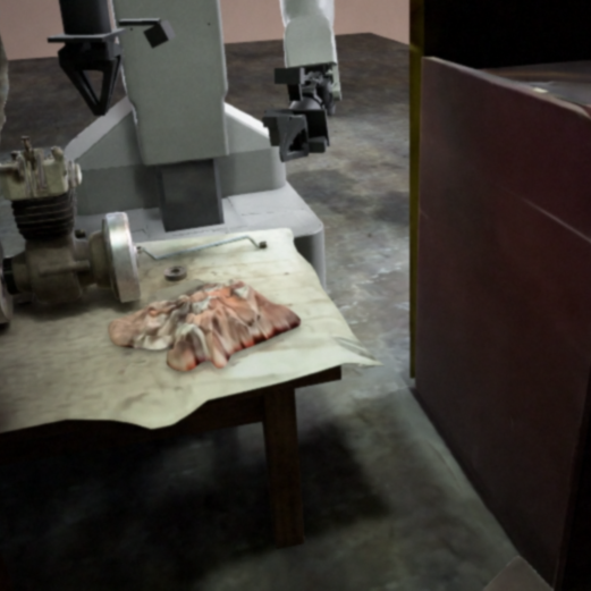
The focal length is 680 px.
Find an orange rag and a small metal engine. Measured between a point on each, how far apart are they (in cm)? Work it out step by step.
Orange rag: at (191, 329), depth ≈ 85.8 cm
Small metal engine: at (32, 187), depth ≈ 85.1 cm
Offset in the image plane ≈ 26.7 cm
Depth offset = 85.8 - 85.1 = 0.7 cm
Total distance = sqrt(offset in the image plane^2 + depth offset^2) = sqrt(26.7^2 + 0.7^2) = 26.7 cm
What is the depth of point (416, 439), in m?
1.173
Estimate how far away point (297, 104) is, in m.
1.113
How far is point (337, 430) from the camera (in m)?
1.199
